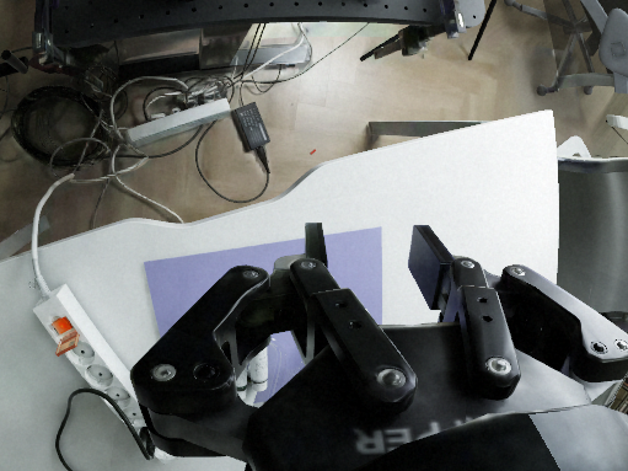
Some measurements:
The spot at pixel (332, 177) is located 0.34 metres from the end effector's fingertips.
From the lens, the spot at pixel (119, 298) is about 0.48 metres away.
Going by the hand-eye camera, the hand must shift toward the spot at pixel (119, 298) down.
The fingertips would come level with the spot at pixel (173, 240) after a forward move of 0.27 metres.
